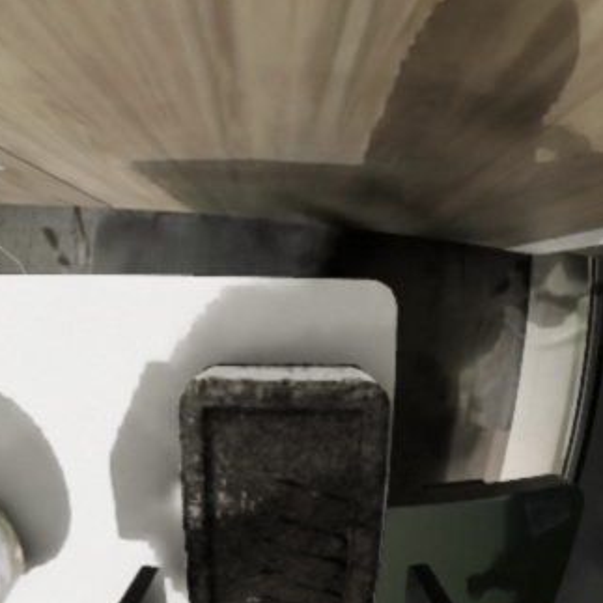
<question>What's the left-right, up-down, front-back correction to get the jaws on point (x=402, y=47)? Tell me briefly.</question>
<answer>Looks like 7.4 centimetres right, 26.0 centimetres up and 9.0 centimetres forward.</answer>
<question>How much left-right adjustment before the fingers are lined up with point (x=307, y=43)? Tell me briefly.</question>
<answer>Maybe 1.4 centimetres right.</answer>
<question>What's the distance from my viewpoint to point (x=307, y=43)? Tell me briefly.</question>
<answer>It's about 24.0 centimetres away.</answer>
<question>Relative to the claw's center line in the wrist camera, how far up or down is point (x=307, y=43)? Tell me briefly.</question>
<answer>Jog 26.7 centimetres up.</answer>
